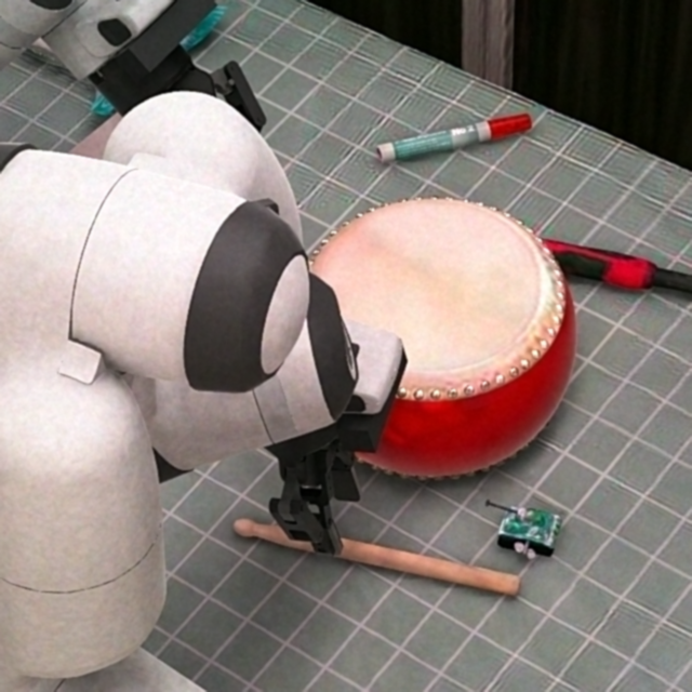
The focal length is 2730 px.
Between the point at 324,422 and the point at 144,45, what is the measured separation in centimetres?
41.6

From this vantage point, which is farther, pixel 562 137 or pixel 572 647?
pixel 562 137

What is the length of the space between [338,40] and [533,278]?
1.516 feet

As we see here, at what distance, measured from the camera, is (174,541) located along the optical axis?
2.179m

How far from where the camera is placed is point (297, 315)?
146.6 cm

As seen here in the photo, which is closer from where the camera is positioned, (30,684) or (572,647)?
(30,684)

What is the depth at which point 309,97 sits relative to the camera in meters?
2.496

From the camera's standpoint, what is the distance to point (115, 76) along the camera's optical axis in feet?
7.148

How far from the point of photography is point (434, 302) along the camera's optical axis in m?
2.162

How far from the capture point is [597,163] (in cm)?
243.0

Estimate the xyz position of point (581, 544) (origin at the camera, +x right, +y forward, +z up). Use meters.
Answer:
(0.187, 2.166, -0.158)

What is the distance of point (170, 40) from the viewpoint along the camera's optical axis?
2.141 metres

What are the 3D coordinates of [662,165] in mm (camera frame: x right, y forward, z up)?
(281, 2427, 160)

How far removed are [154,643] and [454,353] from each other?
325 mm

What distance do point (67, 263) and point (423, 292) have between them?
0.751 meters

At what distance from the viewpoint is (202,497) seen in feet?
7.234

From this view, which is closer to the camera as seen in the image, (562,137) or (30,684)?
(30,684)
